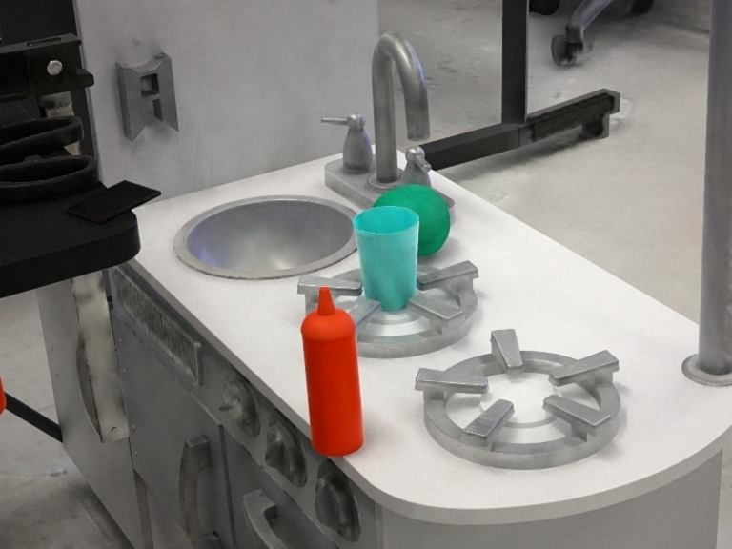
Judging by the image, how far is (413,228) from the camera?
1.07 m

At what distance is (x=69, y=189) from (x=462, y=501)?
329mm

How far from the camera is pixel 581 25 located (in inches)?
115.17

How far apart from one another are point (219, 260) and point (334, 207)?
112 mm

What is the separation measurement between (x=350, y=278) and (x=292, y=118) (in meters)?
0.28

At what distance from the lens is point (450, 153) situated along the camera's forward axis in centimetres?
244.0

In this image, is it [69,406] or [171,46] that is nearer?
[171,46]

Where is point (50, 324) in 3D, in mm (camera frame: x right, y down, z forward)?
(-340, 54, 1579)

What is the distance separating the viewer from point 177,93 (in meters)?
1.30

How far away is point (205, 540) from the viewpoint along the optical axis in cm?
123.5

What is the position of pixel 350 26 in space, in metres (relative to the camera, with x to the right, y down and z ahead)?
(-0.015, -0.232, 1.368)

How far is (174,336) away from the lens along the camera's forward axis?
3.931 ft

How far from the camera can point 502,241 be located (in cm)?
122.3

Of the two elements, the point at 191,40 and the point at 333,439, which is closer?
the point at 333,439

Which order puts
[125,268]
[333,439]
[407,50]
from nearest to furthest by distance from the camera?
[333,439] → [407,50] → [125,268]

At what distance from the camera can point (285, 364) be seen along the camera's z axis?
3.478 ft

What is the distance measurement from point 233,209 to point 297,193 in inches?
2.51
